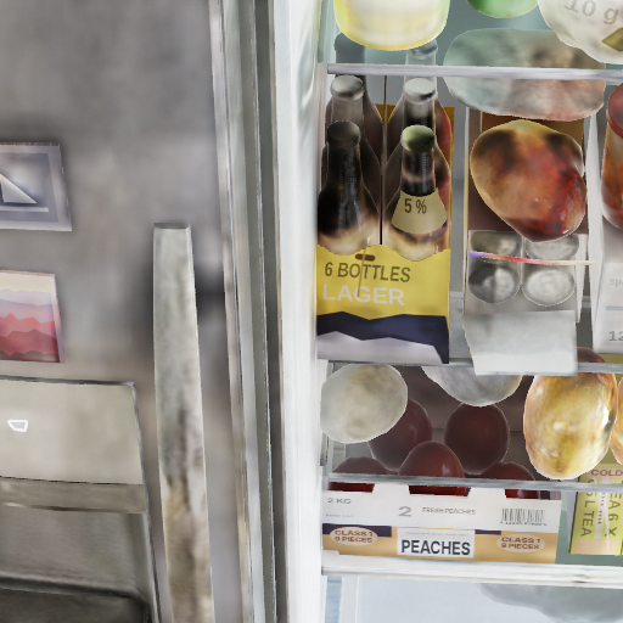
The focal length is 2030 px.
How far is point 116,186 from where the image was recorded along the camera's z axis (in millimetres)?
1355

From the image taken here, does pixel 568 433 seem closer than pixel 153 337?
No

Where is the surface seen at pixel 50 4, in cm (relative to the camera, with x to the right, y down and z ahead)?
(-16.1, -19.0, 125.0)

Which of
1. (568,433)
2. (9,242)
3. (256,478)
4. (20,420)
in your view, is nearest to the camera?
(9,242)

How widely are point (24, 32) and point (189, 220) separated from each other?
0.607 feet

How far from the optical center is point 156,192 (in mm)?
1359

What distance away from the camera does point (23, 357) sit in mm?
1474

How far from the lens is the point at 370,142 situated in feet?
5.832

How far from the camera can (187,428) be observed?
1.462 meters

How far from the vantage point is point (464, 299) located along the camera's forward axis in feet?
5.915

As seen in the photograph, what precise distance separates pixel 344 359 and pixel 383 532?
32.3 centimetres

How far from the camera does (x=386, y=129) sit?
179.7cm

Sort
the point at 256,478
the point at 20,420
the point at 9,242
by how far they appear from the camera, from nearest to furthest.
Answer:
1. the point at 9,242
2. the point at 20,420
3. the point at 256,478

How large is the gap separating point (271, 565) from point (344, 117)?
408 millimetres

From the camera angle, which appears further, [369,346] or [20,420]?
[369,346]

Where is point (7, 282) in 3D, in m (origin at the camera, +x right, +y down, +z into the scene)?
(-0.213, -0.020, 1.421)

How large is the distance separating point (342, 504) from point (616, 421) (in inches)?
12.15

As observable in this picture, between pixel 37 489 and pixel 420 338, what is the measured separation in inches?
14.71

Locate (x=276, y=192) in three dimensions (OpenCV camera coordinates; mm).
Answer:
(-27, -93, 1594)

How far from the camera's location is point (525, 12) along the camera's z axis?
1600mm

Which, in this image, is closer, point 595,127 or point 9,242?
point 9,242

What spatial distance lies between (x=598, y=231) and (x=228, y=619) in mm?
468

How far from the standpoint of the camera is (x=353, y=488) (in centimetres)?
204.0
